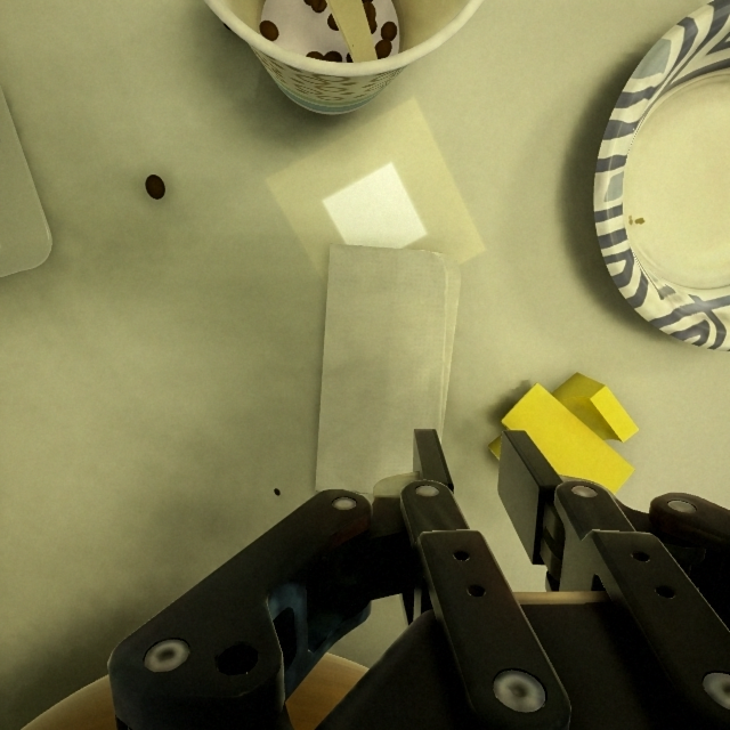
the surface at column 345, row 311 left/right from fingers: 4.1 cm left.
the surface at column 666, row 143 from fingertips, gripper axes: 11.3 cm right, then 10.6 cm up, then 12.8 cm forward.
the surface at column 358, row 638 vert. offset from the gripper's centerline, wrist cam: 15.9 cm down.
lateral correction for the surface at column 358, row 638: Left.
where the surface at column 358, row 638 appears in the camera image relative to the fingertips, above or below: Below.
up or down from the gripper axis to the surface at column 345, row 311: Up.
